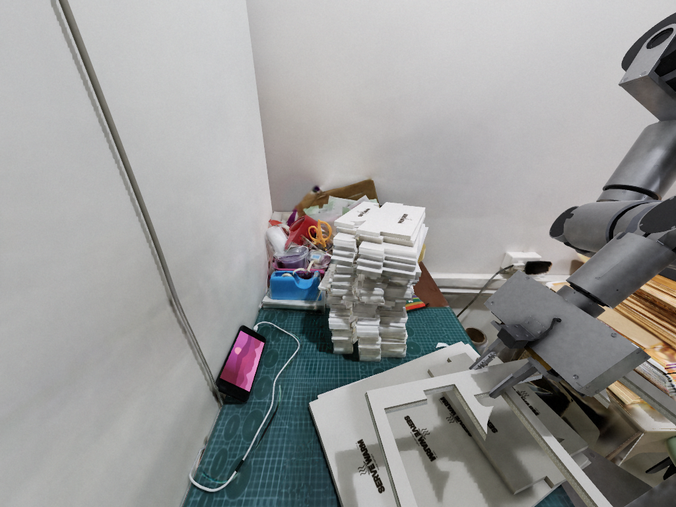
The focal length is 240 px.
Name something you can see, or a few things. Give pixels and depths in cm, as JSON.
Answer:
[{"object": "white wall socket", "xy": [529, 267], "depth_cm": 97.8}, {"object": "blue tape dispenser", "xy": [300, 286], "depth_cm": 73.4}]

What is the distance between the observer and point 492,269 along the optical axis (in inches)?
42.22

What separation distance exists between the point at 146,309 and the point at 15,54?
0.837 feet

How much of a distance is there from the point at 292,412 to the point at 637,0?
1368mm

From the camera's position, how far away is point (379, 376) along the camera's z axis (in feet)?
1.777

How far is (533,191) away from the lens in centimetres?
90.8

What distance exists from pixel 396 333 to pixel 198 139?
1.827 ft

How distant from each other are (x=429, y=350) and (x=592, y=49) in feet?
3.252

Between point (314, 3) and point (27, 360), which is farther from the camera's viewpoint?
point (314, 3)

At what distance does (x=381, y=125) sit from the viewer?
0.798 metres

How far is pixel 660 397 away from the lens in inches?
13.14

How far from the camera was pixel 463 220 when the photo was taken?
960mm

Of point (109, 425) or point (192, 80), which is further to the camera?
point (192, 80)

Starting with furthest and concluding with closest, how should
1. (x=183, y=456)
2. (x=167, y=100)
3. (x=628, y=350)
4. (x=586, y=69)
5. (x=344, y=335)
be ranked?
(x=586, y=69), (x=344, y=335), (x=183, y=456), (x=167, y=100), (x=628, y=350)

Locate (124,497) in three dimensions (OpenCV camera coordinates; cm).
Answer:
(-24.4, 27.9, 27.8)

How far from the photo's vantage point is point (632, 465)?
3.441 ft

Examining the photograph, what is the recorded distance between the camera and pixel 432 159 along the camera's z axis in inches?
33.48

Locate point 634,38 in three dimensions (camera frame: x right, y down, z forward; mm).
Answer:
(854, -619, 699)
